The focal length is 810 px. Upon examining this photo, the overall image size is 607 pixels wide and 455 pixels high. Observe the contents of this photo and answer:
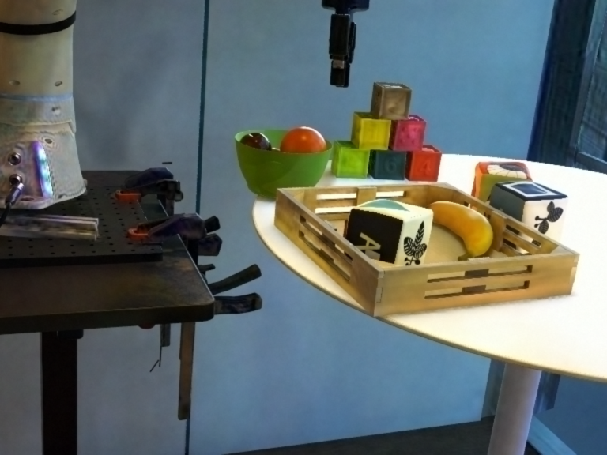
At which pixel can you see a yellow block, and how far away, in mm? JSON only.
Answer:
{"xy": [363, 137], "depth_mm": 1397}

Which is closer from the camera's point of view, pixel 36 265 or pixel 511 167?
pixel 36 265

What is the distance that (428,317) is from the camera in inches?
35.71

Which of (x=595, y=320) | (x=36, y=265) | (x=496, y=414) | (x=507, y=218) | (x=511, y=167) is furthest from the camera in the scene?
(x=496, y=414)

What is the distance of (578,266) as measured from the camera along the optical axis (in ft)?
3.629

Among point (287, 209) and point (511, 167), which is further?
point (511, 167)

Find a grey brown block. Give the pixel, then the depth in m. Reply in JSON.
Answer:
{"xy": [394, 103], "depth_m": 1.388}

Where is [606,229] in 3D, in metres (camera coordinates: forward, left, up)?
(1.275, -0.475, -0.003)

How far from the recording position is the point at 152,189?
4.240ft

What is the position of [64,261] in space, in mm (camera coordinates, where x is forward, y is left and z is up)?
(1036, 304, -44)

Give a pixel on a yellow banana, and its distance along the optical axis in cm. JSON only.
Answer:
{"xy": [476, 242], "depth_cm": 106.9}

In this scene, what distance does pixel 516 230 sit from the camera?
1110 mm

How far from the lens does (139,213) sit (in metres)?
1.219

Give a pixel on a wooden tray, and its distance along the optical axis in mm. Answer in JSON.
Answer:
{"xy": [304, 227], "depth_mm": 1051}

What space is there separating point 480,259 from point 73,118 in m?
0.583

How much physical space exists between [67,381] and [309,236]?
457mm

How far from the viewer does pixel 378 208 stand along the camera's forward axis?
3.202ft

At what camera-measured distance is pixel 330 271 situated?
98.6 cm

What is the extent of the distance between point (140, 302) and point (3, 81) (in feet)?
1.181

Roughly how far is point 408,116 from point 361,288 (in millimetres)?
558

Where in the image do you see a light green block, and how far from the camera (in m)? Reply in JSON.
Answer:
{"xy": [341, 167], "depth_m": 1.411}

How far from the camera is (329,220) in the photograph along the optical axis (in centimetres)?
117.5

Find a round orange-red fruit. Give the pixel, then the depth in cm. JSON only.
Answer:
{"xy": [316, 144], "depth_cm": 122.2}
